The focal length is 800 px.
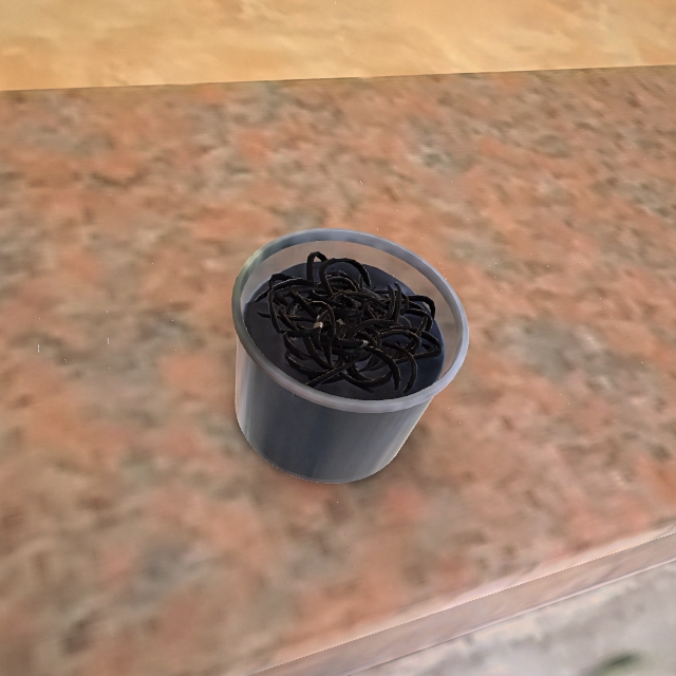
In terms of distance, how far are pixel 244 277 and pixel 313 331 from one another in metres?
0.029

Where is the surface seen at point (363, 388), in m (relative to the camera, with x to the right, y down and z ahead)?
(0.008, 0.016, 0.250)

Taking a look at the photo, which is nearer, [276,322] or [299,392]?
[299,392]

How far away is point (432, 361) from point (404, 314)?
0.068ft

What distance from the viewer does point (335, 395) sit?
247mm

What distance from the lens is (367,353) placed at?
0.257 meters

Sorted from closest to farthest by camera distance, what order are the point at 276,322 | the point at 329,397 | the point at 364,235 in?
the point at 329,397 < the point at 276,322 < the point at 364,235

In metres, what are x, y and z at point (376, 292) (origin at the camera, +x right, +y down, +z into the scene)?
(0.013, -0.016, 0.278)

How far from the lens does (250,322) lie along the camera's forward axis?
0.259m

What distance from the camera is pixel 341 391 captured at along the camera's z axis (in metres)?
0.248

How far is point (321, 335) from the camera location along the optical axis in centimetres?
25.6

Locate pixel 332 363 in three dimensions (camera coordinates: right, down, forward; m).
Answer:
(-0.002, 0.008, 0.253)

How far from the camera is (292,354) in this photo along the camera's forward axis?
253 mm

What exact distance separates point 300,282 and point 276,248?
0.050 feet

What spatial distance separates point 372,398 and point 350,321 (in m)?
0.029

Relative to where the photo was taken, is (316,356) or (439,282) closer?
(316,356)

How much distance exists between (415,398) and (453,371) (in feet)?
0.060

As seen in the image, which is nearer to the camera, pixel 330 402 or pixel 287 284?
pixel 330 402

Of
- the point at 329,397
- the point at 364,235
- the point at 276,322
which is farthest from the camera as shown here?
the point at 364,235

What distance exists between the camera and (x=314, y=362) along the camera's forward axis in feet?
0.826

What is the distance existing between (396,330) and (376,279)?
2.8cm

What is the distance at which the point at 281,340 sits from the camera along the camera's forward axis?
25.6 centimetres

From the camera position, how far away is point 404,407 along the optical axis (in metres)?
0.240
